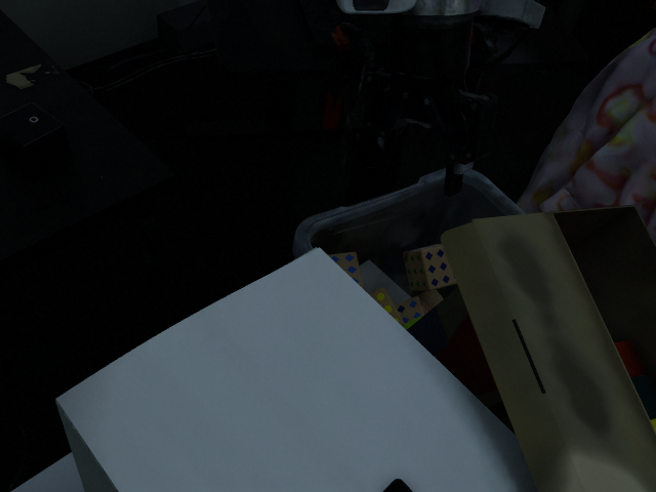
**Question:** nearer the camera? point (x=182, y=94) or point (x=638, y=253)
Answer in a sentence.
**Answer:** Of point (x=182, y=94) and point (x=638, y=253), the shallower in depth is point (x=638, y=253).

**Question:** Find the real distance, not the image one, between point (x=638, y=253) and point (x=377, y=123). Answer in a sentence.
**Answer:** Going straight from point (x=638, y=253) to point (x=377, y=123) covers 28.1 cm.

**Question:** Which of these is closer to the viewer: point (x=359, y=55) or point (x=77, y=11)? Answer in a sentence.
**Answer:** Comparing point (x=359, y=55) with point (x=77, y=11), the nearer to the camera is point (x=359, y=55).

